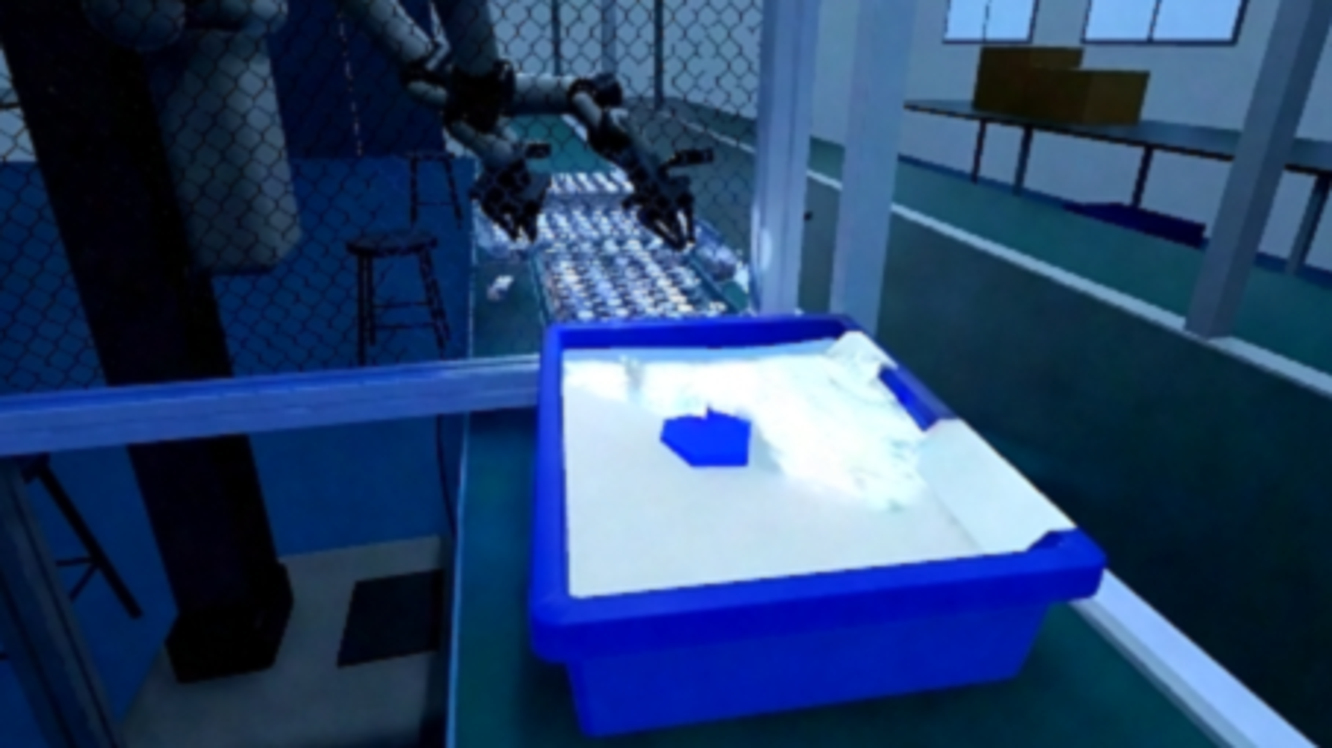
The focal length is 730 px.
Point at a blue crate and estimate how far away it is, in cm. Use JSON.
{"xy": [899, 558], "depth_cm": 43.8}
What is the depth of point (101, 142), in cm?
83.8
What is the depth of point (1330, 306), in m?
1.175
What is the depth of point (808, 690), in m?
0.421
